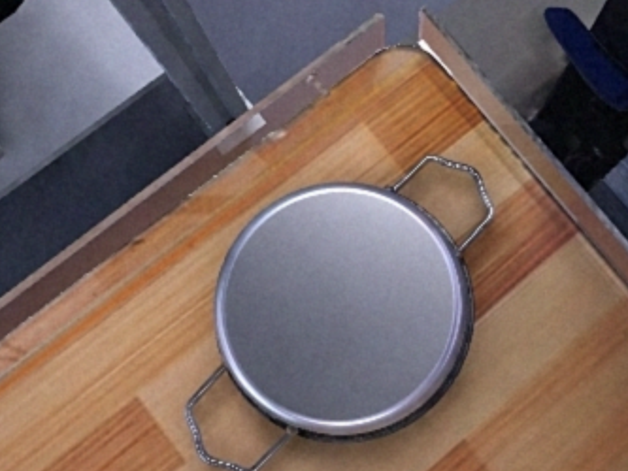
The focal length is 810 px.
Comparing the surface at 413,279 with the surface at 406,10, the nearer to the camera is the surface at 413,279.
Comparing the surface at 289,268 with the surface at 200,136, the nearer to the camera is the surface at 289,268.
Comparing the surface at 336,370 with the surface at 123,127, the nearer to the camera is the surface at 336,370.
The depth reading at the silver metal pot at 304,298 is twenty-eight centimetres.
